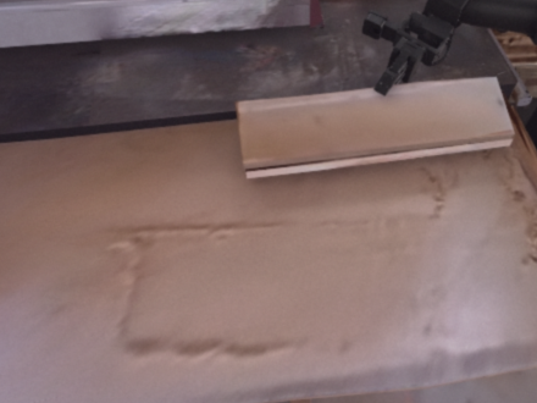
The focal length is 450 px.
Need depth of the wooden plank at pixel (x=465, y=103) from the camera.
35.1 in
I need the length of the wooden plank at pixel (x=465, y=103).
21.0 in
